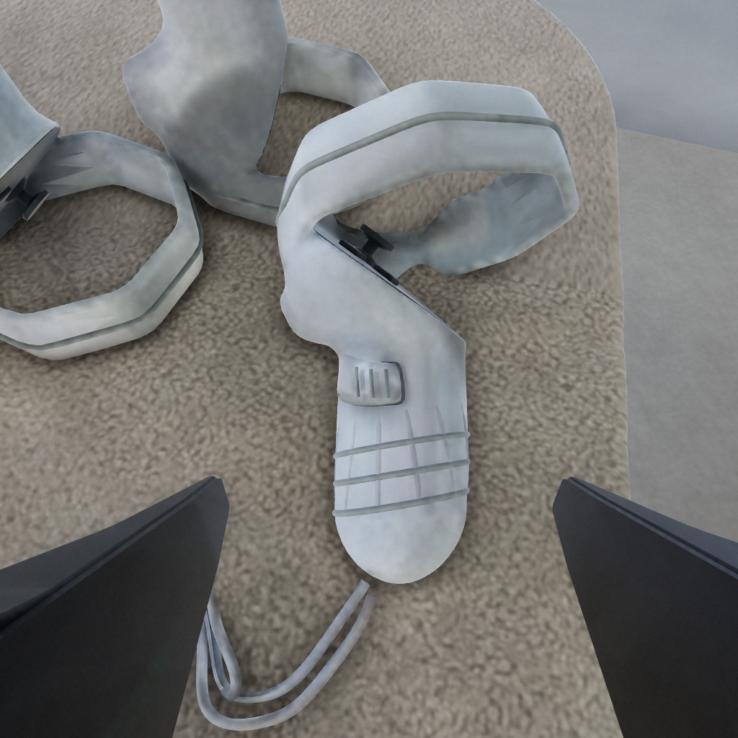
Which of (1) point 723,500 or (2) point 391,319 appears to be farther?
(1) point 723,500

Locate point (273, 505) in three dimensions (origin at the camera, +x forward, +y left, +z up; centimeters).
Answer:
(18.6, 3.0, -4.3)

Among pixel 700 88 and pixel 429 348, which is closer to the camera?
pixel 429 348

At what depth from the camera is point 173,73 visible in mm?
201

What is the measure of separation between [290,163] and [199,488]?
18.8 centimetres

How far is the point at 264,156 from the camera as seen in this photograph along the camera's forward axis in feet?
0.86

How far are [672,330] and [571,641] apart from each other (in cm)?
112.5

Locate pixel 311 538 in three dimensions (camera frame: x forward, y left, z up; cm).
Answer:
(18.1, 1.8, -5.3)

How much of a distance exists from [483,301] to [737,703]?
0.551 feet

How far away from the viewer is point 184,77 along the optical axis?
201 mm

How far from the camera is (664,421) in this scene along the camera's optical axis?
104.8 cm

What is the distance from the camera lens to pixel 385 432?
16.3 centimetres

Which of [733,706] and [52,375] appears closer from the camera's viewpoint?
[733,706]

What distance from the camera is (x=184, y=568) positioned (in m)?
0.10

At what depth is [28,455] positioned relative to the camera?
192 millimetres

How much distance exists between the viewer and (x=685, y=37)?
162.3 centimetres

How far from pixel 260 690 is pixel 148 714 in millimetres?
81
